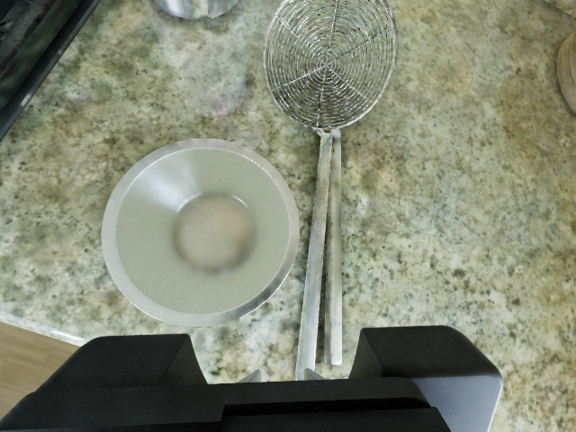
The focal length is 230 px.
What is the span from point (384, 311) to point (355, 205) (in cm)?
11.4

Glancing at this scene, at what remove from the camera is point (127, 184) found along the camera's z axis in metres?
0.169

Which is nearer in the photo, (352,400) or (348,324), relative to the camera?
(352,400)

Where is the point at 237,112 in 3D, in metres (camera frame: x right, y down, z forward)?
(-0.054, -0.109, 0.247)

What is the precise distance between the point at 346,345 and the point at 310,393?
0.750 feet

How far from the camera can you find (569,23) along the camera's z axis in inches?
14.32

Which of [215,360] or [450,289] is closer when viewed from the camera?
[215,360]

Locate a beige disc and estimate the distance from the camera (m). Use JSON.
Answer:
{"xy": [568, 93], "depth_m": 0.329}

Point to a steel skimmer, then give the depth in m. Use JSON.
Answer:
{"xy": [335, 266], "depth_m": 0.227}

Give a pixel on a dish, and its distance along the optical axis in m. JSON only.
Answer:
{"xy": [211, 238], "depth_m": 0.218}

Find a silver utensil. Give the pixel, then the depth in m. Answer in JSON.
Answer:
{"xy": [310, 316], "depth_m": 0.214}

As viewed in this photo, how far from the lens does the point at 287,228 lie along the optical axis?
0.188 m

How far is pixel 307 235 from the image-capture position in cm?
24.0

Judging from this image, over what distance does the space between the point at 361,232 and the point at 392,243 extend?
0.038 metres

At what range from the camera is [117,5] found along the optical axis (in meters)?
0.243

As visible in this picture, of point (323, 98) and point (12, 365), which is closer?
point (323, 98)

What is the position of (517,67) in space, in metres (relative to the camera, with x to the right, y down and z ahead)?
(0.323, -0.209, 0.329)

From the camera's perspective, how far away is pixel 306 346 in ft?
0.689

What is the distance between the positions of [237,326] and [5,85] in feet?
0.944

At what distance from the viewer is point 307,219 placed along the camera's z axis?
0.796 feet

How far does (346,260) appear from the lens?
243 millimetres
